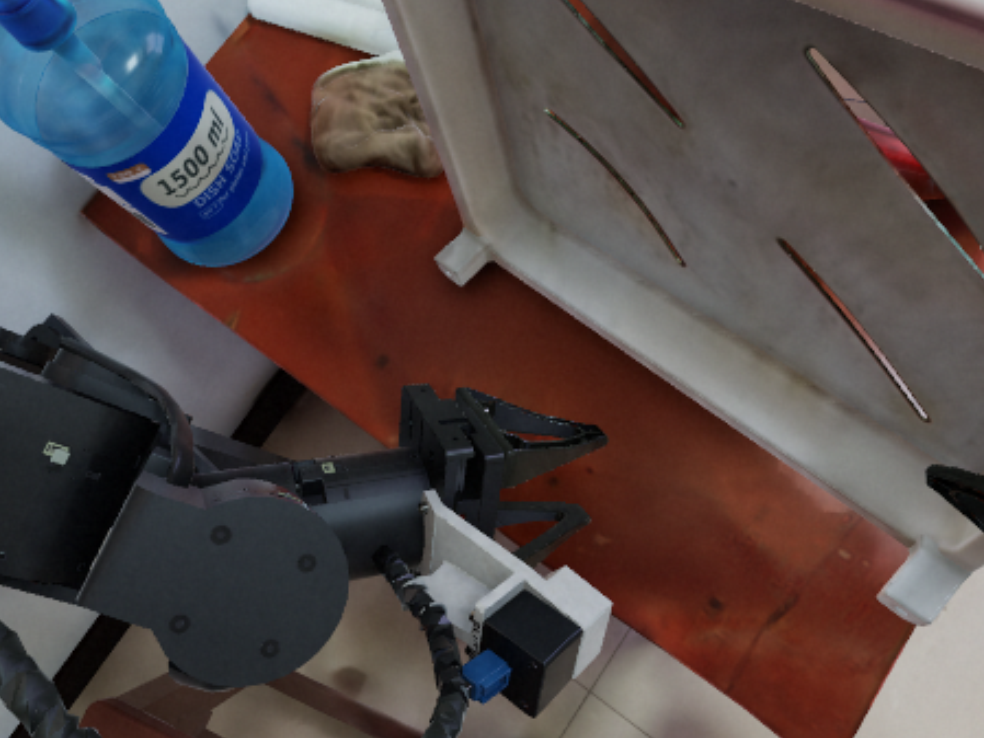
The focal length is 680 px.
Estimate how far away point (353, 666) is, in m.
0.961
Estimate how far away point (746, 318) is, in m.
0.415
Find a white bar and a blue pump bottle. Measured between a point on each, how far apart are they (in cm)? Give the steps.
White bar: pixel (325, 25), depth ~ 59.4 cm
Blue pump bottle: pixel (115, 108), depth ~ 39.1 cm
Difference in the image plane ~ 17.1 cm
Depth difference = 59.4 - 39.1 = 20.3 cm
Distance = sqrt(difference in the image plane**2 + depth difference**2) = sqrt(17.1**2 + 20.3**2) = 26.5 cm
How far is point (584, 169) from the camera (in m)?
0.431
